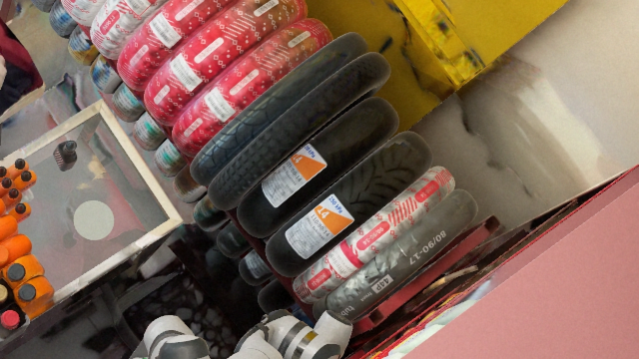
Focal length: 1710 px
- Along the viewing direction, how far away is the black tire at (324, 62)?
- 4.26 m from the camera.
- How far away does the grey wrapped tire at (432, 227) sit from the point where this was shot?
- 4.29 m from the camera.
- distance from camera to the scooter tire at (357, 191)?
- Roughly 4.27 m.
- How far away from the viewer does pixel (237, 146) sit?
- Depth: 4.25 m.
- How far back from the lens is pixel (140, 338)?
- Depth: 5.06 m.
